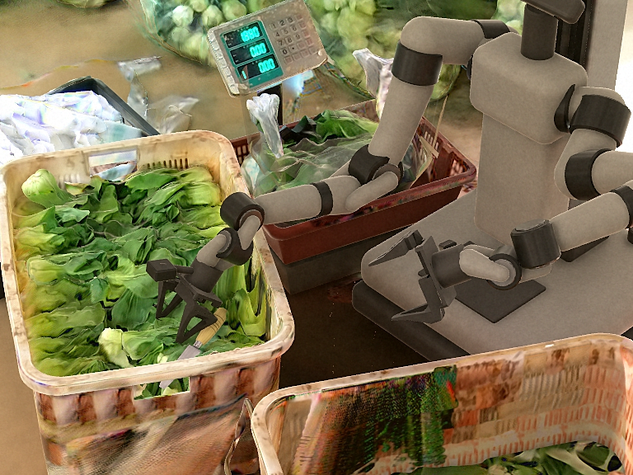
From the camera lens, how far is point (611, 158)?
2.552 meters

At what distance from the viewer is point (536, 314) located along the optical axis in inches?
113.65

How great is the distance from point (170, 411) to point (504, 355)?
582 millimetres

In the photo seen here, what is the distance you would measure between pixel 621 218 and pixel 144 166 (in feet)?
3.732

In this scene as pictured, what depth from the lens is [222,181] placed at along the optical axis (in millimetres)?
3087

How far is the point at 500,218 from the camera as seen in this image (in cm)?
292.2

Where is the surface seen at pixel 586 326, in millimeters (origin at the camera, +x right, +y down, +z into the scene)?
(500, 166, 2867)

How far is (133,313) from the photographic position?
287.6 cm

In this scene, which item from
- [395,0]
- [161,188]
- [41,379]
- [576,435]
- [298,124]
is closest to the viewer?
[41,379]

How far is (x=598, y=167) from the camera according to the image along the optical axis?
8.424 ft

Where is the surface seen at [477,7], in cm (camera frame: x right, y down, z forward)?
(39.5, -56.5, 379.8)

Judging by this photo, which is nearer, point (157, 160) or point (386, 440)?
point (386, 440)

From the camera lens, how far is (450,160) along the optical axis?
10.791 ft

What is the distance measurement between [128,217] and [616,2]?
1035mm

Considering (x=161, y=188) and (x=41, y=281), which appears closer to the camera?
(x=41, y=281)

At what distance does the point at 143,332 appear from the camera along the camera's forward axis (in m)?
2.800

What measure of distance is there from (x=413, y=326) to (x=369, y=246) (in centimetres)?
30.5
